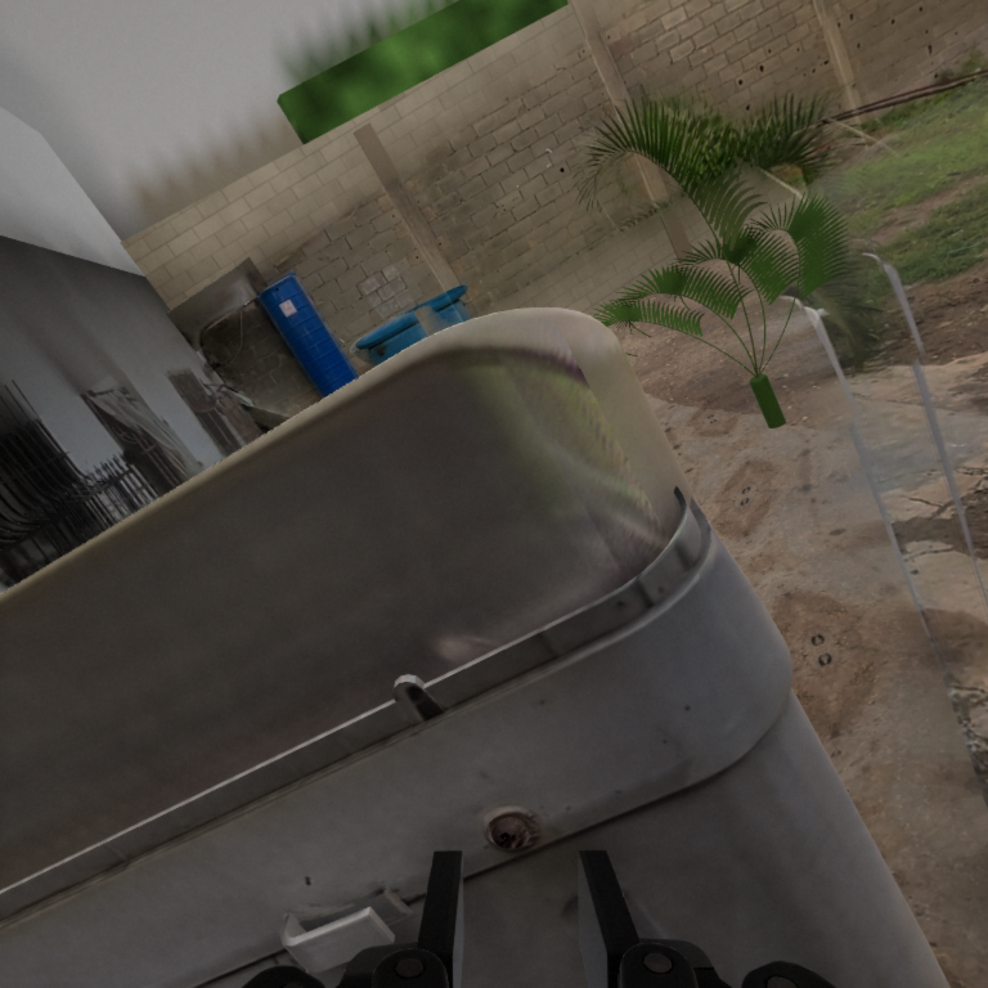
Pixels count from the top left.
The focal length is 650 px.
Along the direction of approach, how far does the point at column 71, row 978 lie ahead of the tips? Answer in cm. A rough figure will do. 3 centimetres
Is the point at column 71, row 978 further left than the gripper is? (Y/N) Y
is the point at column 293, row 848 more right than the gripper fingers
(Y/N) N
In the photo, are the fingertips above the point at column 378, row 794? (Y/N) N
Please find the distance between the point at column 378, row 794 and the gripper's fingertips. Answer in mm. 40 millimetres
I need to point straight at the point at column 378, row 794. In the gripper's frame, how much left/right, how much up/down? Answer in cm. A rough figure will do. left 3 centimetres / up 2 centimetres
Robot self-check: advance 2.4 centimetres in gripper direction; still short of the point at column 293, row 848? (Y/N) N
